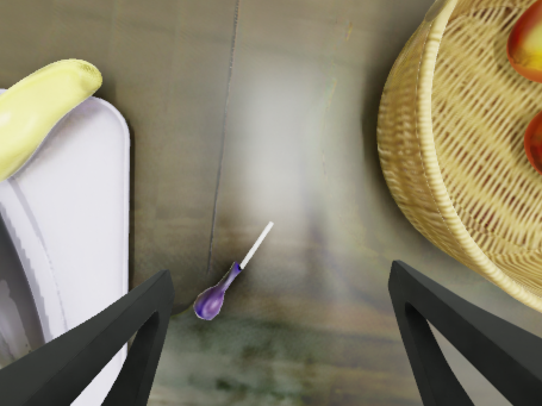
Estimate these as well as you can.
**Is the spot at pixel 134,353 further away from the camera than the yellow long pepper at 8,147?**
Nope

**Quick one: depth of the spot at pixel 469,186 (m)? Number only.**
0.232

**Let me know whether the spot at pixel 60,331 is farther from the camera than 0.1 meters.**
Yep

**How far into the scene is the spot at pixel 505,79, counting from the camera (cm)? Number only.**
22.5

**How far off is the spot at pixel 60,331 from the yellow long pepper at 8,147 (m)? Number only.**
0.142

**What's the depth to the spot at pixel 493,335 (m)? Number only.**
0.063

